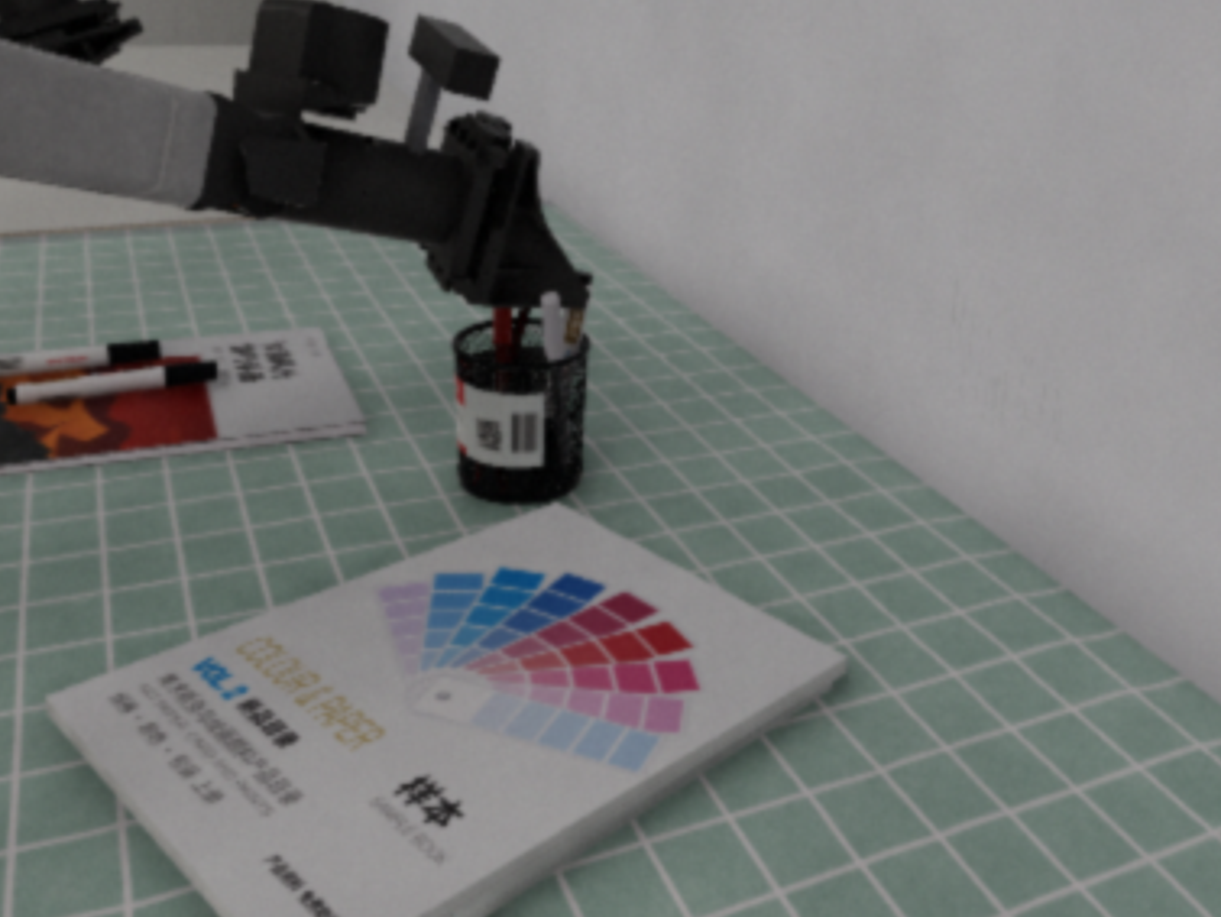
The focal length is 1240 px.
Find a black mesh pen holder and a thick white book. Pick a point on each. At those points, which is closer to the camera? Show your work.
Black mesh pen holder: at (484, 429), depth ≈ 77.3 cm
Thick white book: at (286, 750), depth ≈ 52.8 cm
Compare the depths: 52.8 < 77.3
Answer: thick white book
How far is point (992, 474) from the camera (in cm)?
78.8
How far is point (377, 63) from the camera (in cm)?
69.6
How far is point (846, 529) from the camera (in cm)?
78.4
